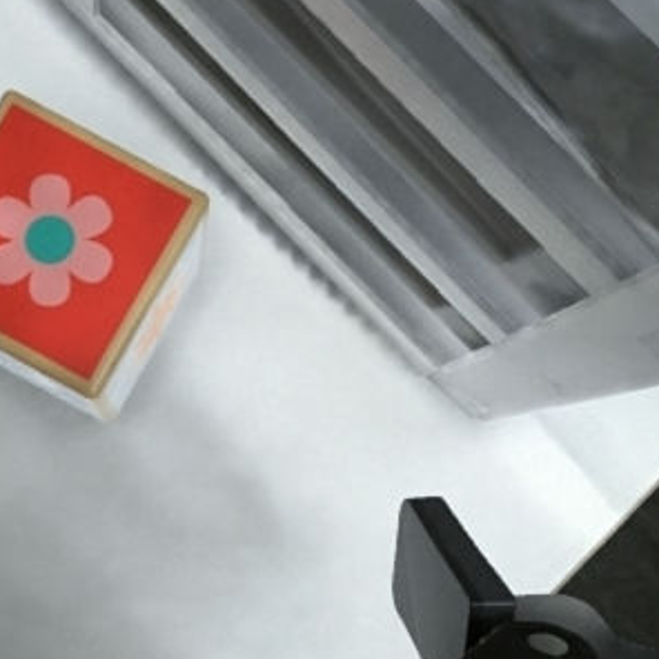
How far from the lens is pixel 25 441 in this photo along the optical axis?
0.260 meters

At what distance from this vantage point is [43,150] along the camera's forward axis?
0.217m

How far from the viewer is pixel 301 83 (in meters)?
0.233

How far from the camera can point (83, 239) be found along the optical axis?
0.215 metres

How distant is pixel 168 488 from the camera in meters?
0.265

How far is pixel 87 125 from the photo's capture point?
27.9 centimetres

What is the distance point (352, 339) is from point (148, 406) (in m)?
0.065

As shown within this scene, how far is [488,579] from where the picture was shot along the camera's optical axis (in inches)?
5.20

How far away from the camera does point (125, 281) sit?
0.215 m

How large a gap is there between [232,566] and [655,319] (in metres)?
0.146

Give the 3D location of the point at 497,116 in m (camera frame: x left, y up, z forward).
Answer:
(-0.030, 0.039, 0.180)

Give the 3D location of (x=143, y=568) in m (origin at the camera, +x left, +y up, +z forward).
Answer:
(0.054, -0.070, 0.260)

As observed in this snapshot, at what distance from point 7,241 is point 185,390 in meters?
0.078
